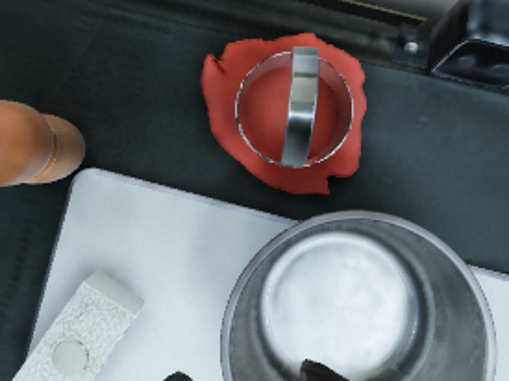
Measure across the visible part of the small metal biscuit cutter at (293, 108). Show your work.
Real size ≈ 5.8 cm
Opposite edges: (254, 66), (334, 152)
Apparent size = √((334 - 254)² + (152 - 66)²) = 117 px
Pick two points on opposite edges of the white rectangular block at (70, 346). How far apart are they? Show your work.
Real size ≈ 3.3 cm
Opposite edges: (48, 330), (101, 369)
Apparent size = √((101 - 48)² + (369 - 330)²) = 66 px
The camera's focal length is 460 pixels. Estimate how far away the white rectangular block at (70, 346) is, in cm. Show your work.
Distance = focal length · real size / apparent size = 460 · 3.3 / 66 = 23.0 cm
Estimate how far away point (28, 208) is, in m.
0.265
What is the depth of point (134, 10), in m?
0.269
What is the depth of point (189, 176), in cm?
26.4
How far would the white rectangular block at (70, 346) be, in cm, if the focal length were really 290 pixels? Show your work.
Distance = focal length · real size / apparent size = 290 · 3.3 / 66 = 14.5 cm
